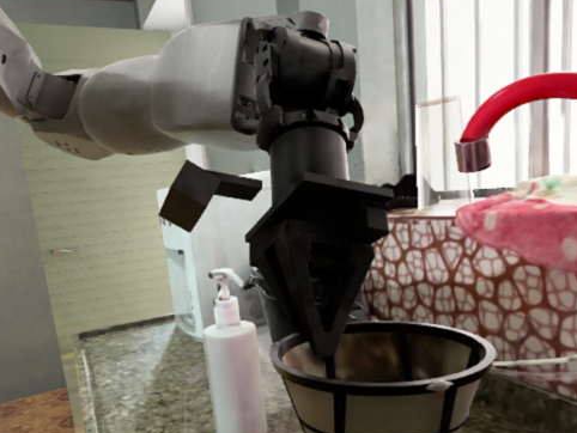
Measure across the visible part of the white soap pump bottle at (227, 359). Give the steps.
Actual span ≈ 7.1 cm
Edge pixels: (206, 362), (258, 355)
Span in the image = √((258 - 206)² + (362 - 355)²) = 52 px
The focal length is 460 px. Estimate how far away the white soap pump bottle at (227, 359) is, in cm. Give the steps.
Depth = focal length × actual span / span in the image = 460 × 7.1 / 52 = 62.8 cm
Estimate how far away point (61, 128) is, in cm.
58.7
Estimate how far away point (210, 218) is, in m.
1.032
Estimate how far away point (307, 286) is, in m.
0.294
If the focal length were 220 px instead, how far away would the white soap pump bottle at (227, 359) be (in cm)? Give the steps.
Depth = focal length × actual span / span in the image = 220 × 7.1 / 52 = 30.0 cm
